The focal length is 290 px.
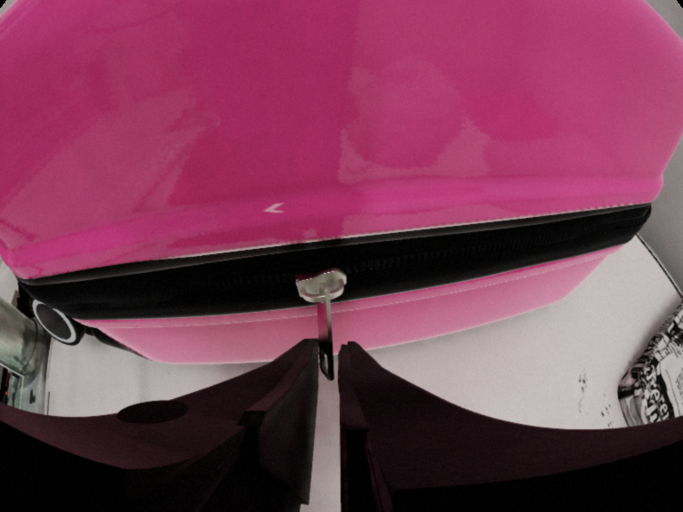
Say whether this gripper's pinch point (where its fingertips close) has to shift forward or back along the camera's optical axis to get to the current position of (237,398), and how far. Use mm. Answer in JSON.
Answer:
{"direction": "back", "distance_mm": 56}

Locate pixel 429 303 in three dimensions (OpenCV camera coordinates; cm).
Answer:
(3.9, 2.1, 12.2)

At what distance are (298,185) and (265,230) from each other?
0.046 feet

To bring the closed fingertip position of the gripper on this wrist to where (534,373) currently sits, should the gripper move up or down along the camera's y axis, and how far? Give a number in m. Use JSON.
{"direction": "down", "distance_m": 0.061}

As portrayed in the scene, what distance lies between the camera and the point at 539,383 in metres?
0.163

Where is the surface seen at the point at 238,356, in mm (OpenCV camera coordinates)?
(-57, 56, 148)

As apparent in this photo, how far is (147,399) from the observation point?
0.162 metres

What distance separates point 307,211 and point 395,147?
1.00 inches

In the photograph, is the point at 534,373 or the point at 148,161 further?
the point at 534,373

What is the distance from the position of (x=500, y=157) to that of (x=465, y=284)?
5.5 centimetres

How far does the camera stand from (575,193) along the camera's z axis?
0.075 meters

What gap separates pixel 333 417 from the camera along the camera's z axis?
162mm

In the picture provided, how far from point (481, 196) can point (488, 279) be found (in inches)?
1.89

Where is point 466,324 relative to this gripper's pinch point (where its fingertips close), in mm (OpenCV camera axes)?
(79, 15, 67)

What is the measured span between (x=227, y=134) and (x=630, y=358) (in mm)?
328

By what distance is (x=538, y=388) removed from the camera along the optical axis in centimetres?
16.1

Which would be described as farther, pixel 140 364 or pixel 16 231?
pixel 140 364

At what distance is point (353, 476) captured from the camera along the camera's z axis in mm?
23

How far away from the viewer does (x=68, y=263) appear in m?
0.066

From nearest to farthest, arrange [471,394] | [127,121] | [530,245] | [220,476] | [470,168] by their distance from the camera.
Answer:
[220,476] → [127,121] → [470,168] → [530,245] → [471,394]

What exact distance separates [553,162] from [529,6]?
48 millimetres

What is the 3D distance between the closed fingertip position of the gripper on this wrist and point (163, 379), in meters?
0.165

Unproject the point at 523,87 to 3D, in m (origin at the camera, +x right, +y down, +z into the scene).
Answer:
(0.042, -0.039, 0.050)

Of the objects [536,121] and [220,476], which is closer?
[220,476]

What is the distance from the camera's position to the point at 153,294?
0.081 meters

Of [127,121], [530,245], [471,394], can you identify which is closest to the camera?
[127,121]

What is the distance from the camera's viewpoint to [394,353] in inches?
7.39
